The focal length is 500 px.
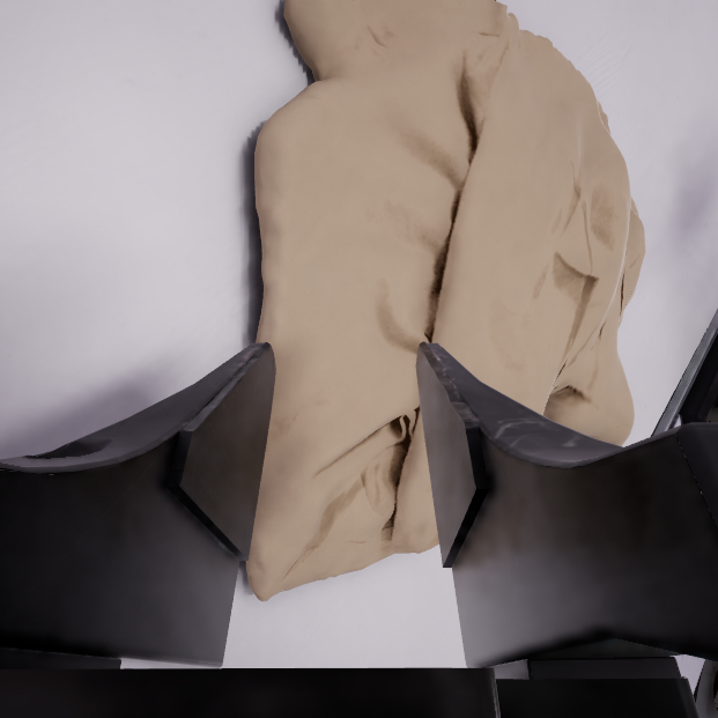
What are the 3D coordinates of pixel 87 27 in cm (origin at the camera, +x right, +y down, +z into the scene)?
(-9.5, -11.6, 17.3)

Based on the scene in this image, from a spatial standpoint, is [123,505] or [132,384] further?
[132,384]

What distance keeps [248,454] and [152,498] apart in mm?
46

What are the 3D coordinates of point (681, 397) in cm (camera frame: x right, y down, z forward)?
(40.3, 4.8, 62.2)

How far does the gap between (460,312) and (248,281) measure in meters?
0.108

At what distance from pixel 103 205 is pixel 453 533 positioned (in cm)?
16.7

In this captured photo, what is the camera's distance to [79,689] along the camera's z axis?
0.075ft

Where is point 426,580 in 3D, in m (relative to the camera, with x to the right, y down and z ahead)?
(0.044, 0.146, 0.326)

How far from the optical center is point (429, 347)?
135 mm

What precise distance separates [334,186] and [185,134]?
6.3cm

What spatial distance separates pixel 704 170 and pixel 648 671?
0.702 meters

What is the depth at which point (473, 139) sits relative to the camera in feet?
0.833

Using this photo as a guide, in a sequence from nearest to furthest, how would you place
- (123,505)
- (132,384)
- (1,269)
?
(123,505) → (1,269) → (132,384)

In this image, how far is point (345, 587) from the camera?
279mm

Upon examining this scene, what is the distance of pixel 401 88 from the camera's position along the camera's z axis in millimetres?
233

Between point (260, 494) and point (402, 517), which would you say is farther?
point (402, 517)

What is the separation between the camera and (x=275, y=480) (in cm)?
22.0

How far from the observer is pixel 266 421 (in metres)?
0.137

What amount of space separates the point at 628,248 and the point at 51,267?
1.200 ft

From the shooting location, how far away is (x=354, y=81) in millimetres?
224

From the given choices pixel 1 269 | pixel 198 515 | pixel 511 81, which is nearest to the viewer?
pixel 198 515

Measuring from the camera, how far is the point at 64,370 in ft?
0.585
